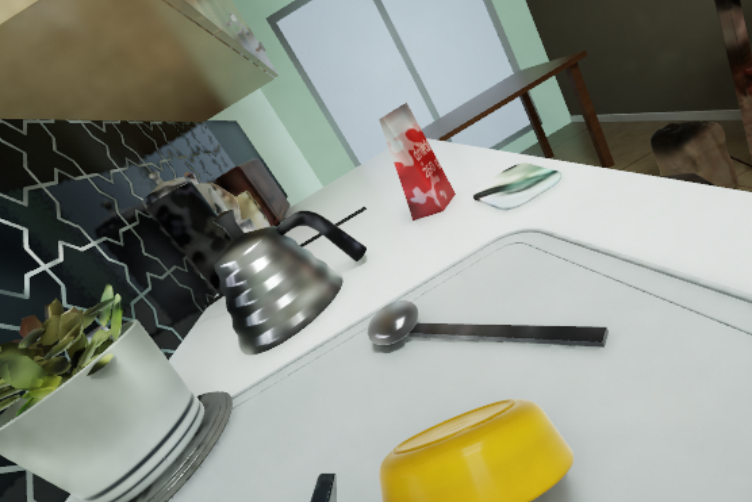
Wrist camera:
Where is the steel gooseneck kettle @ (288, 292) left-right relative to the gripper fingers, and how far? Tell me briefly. Best guess: 121 millimetres to the left.
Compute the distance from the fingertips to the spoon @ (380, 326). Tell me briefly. Estimated at 157 millimetres.
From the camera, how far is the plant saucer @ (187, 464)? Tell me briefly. Close to 312 millimetres.
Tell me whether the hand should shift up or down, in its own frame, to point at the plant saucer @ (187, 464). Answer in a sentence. You'd move down.
